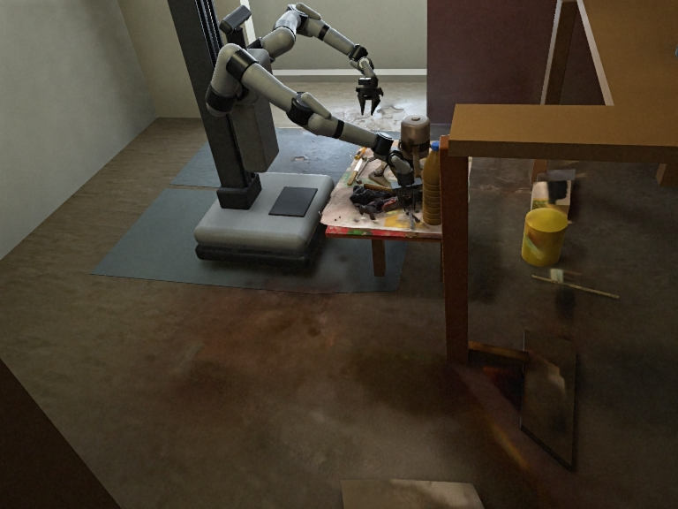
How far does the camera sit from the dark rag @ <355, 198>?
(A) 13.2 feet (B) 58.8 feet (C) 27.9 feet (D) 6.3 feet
D
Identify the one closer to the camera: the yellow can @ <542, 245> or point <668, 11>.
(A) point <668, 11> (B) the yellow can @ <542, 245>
A
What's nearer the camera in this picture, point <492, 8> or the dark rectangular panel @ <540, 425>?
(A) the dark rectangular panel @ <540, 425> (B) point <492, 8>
A
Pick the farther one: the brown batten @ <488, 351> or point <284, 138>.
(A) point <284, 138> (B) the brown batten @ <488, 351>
A
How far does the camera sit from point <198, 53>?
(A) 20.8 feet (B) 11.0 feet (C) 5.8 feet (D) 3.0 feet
C
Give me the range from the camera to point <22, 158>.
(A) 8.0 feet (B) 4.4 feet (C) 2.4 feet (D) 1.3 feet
A
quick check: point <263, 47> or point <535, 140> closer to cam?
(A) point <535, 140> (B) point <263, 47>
A
